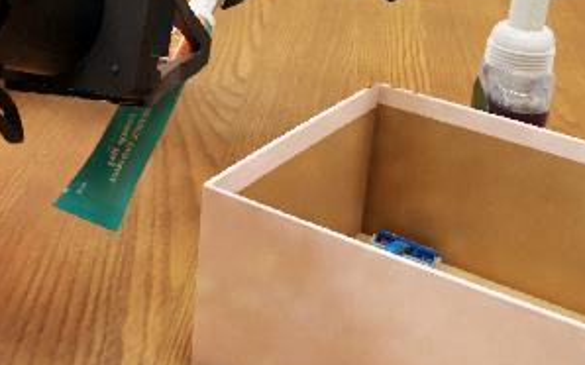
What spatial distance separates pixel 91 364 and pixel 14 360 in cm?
3.8

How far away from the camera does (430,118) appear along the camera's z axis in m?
0.606

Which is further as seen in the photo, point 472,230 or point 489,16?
point 489,16

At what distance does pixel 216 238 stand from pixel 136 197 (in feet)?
0.689

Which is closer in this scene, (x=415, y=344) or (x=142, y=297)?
(x=415, y=344)

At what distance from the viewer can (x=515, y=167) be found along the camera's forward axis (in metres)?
0.590

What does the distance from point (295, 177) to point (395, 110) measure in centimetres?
9.5

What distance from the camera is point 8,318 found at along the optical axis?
53.8 centimetres

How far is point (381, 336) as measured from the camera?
44.8 cm

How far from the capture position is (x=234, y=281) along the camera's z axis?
482 mm

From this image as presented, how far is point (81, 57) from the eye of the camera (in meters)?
0.431

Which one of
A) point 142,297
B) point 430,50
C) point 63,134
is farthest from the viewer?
point 430,50

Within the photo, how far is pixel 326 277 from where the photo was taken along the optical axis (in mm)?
452

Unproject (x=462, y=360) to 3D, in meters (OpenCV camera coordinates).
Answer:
(0.069, 0.073, 0.431)

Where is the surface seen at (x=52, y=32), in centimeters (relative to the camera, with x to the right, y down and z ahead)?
(-9.7, -6.1, 40.7)

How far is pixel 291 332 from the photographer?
1.554 ft

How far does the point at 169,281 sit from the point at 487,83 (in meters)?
0.235

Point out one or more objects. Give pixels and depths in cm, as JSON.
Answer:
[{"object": "blue razor", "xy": [401, 244], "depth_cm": 61.7}, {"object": "open box", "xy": [366, 326], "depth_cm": 45.0}]
